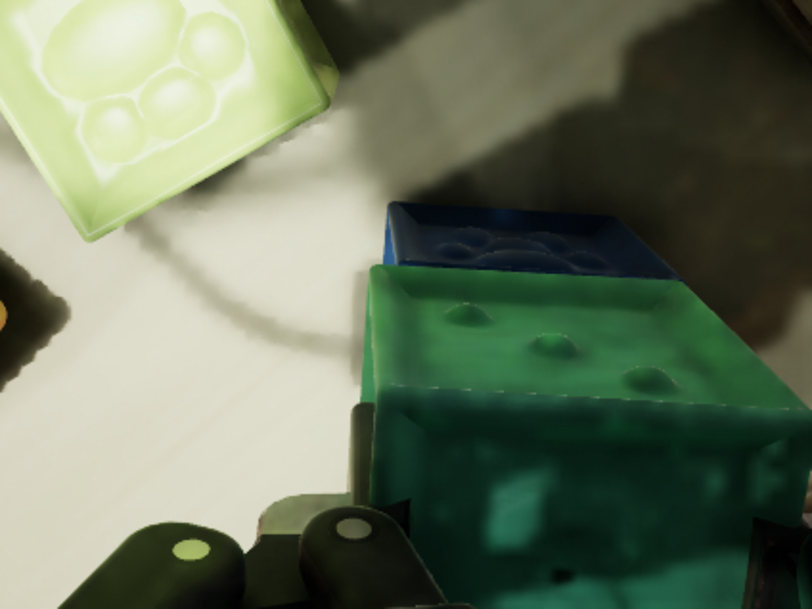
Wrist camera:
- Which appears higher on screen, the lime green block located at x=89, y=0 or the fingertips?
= the lime green block located at x=89, y=0
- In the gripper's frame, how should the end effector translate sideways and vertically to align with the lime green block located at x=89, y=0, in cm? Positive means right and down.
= [-7.6, -7.0]
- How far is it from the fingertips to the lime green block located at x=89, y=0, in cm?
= 11.0
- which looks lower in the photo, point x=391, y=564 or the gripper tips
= point x=391, y=564
